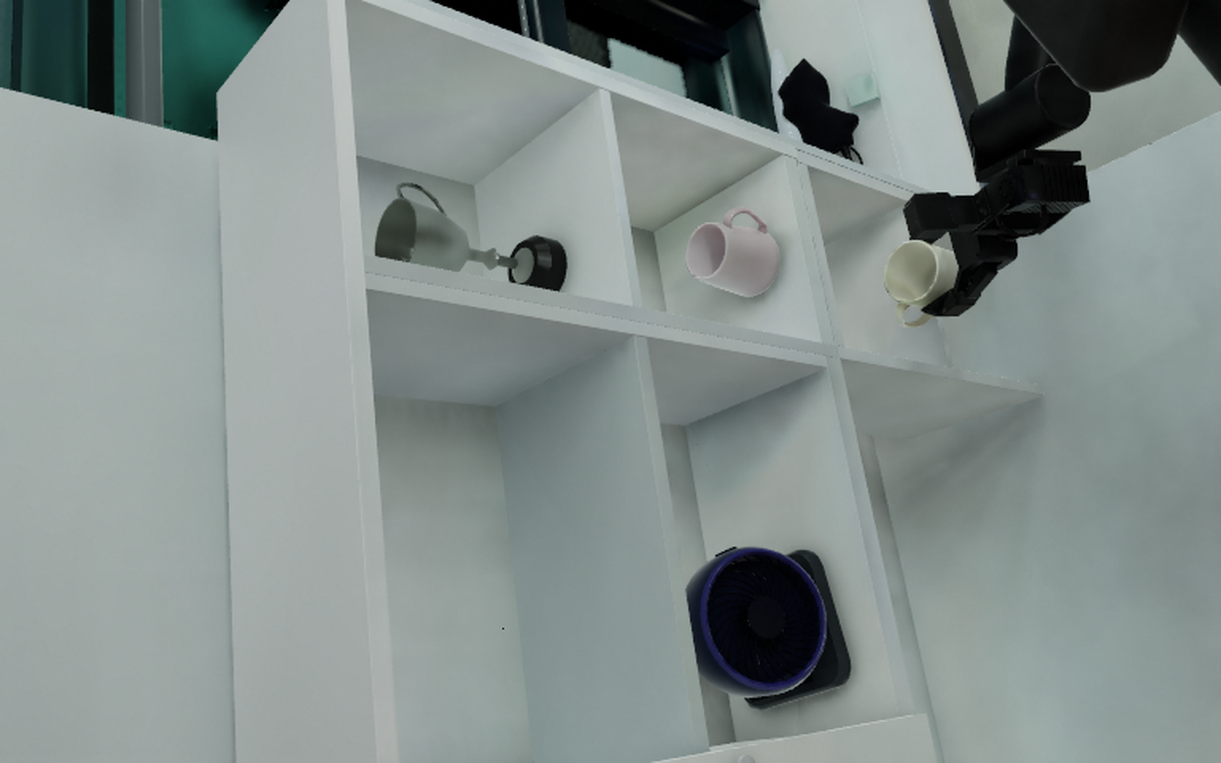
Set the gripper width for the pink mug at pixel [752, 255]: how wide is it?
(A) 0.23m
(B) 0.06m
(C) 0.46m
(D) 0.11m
D
